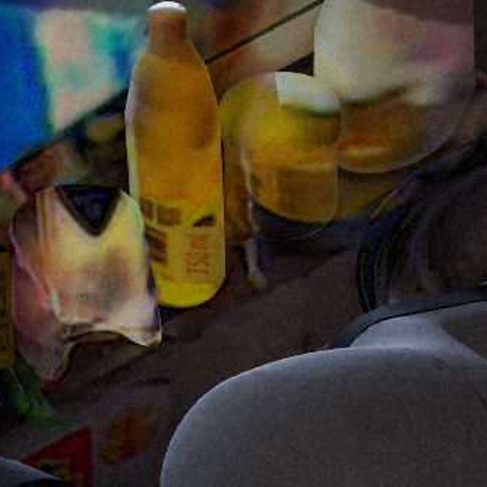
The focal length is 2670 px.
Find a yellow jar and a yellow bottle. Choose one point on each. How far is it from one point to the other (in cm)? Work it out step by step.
Yellow jar: pixel (294, 192), depth ≈ 198.0 cm
Yellow bottle: pixel (195, 230), depth ≈ 191.1 cm
Gap in the image plane ≈ 7.7 cm
Depth gap = 198.0 − 191.1 = 6.9 cm
Straight-line distance = √(gap in the image plane² + depth gap²) = √(7.7² + 6.9²) = 10.3 cm
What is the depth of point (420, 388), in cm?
99.5
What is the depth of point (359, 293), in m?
1.948
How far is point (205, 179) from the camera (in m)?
1.891
